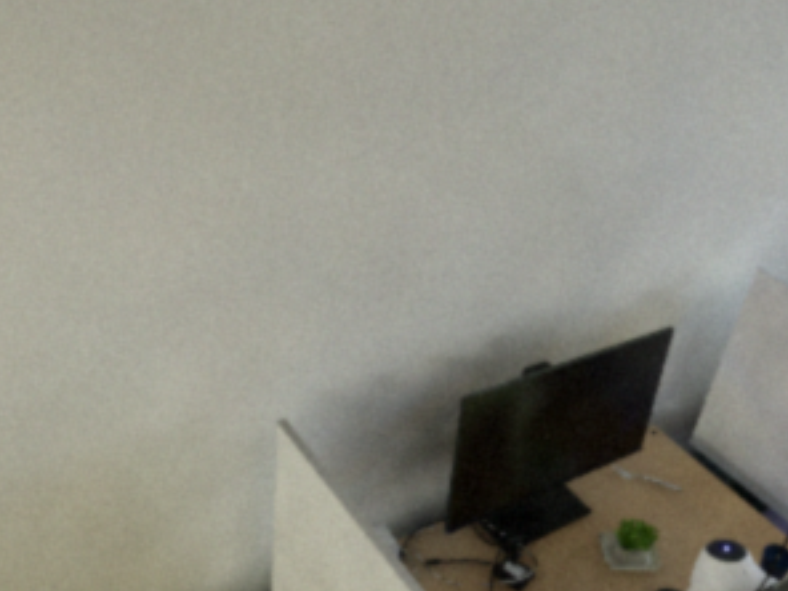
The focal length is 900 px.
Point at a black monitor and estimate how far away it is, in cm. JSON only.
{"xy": [504, 435], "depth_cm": 192.1}
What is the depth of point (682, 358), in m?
2.659
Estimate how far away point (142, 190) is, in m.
1.315
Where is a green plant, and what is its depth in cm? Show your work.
Location: (645, 555)
Edges: (601, 544), (654, 544)
Size in the image = 654 − 601 = 53 px
Real size ≈ 13.3 cm
Distance = focal length × real size ÷ size in the image = 900 × 13.3 ÷ 53 = 225.8 cm
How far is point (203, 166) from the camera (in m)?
1.355
